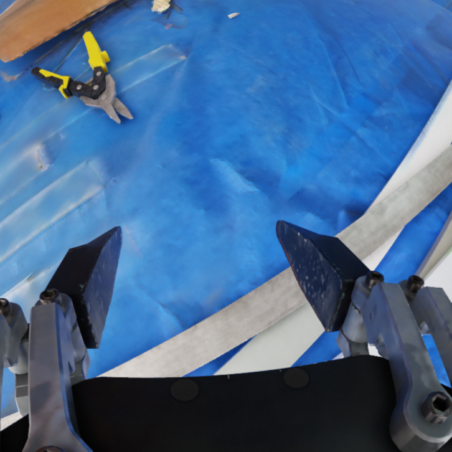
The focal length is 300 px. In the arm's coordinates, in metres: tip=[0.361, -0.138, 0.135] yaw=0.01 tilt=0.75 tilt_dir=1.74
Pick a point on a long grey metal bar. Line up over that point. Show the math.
Long grey metal bar: pixel (247, 310)
Where the gripper would land: (215, 279)
Offset right in the image ≈ 0.029 m
Offset up in the image ≈ -0.035 m
Image right, in the arm's axes = (cos(yaw), sin(yaw)) = (cos(0.01), sin(0.01)) = (1.000, 0.010)
Image up, in the arm's axes = (-sin(yaw), cos(yaw)) = (-0.010, 1.000)
Move = offset right × image right + offset up × image up = 0.029 × (1.000, 0.010) + (-0.035) × (-0.010, 1.000) = (0.029, -0.035) m
Target = tip + move = (0.361, -0.138) + (0.029, -0.035) = (0.390, -0.173) m
Distance to move = √(0.029² + (-0.035)²) = 0.045 m
Lined up before moving (within 0.02 m)? 0.045 ≥ 0.02, so no
